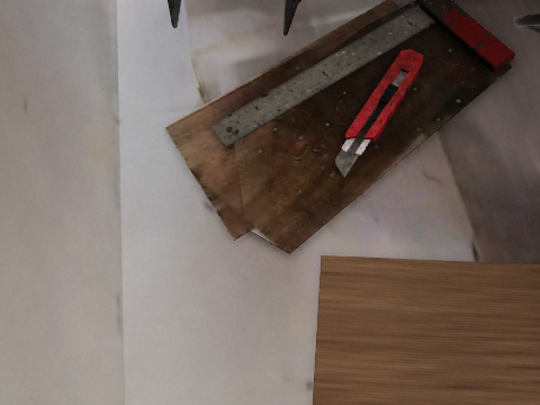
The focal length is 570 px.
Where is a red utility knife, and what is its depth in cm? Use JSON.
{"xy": [407, 62], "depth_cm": 59.5}
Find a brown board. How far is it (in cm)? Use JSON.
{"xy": [217, 187], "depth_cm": 56.1}
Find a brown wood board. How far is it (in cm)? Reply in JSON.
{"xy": [300, 142], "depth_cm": 57.3}
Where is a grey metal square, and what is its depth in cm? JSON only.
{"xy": [404, 28], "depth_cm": 62.7}
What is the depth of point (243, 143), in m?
0.58
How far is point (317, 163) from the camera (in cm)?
56.0
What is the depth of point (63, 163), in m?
0.44
